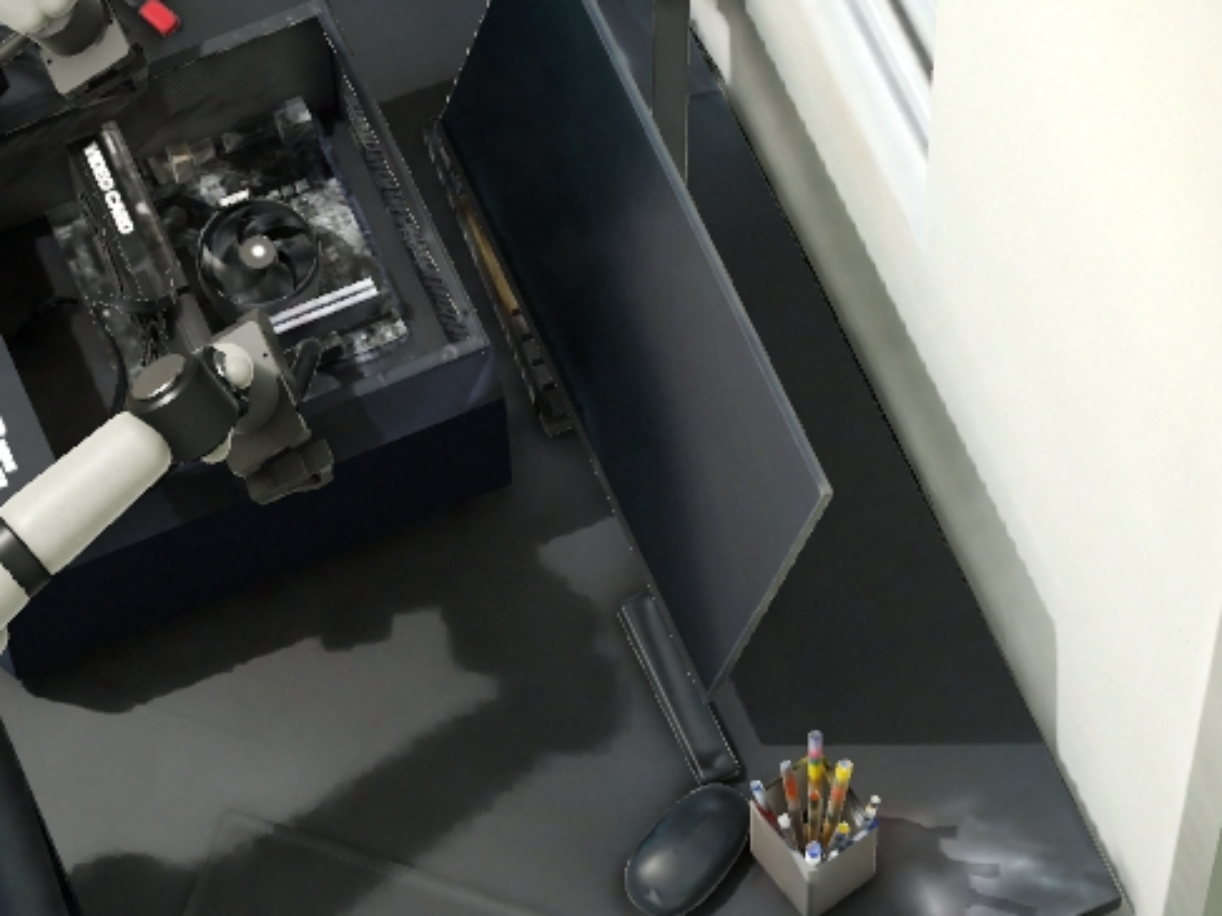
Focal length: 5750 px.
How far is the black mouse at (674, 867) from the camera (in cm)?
457.0
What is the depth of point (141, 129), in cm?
458.4
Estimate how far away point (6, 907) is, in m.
4.344
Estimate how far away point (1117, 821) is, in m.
4.381
